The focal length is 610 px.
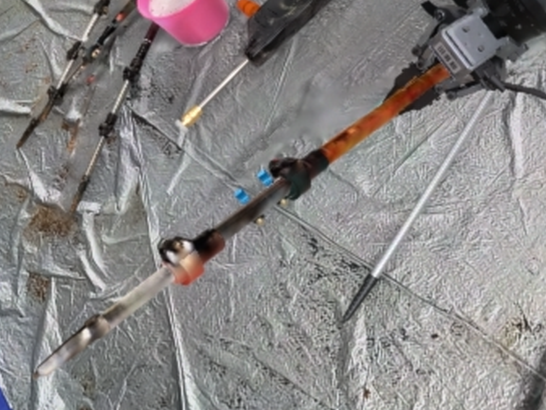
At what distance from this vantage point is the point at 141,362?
2.975 ft

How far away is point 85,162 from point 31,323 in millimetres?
314

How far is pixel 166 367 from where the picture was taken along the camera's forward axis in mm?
887

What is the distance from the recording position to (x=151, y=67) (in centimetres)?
113.8

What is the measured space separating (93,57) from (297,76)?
45.9cm

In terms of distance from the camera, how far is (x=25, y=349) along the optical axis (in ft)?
3.33

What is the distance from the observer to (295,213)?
0.90 metres

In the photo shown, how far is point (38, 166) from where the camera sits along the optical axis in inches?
46.06

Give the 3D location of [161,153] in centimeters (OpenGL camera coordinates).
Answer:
(-19.4, 9.1, -104.4)

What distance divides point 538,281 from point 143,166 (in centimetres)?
67.6

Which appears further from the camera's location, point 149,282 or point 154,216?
point 154,216

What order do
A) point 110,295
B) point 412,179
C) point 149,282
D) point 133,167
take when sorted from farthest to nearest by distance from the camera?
point 133,167 > point 110,295 > point 412,179 > point 149,282

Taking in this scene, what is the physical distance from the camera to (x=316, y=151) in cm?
54.8

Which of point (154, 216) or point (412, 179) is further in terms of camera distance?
point (154, 216)

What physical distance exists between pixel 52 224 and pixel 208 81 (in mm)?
392

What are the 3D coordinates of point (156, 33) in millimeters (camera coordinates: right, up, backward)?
(-230, 337, -1148)

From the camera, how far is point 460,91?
0.54 meters
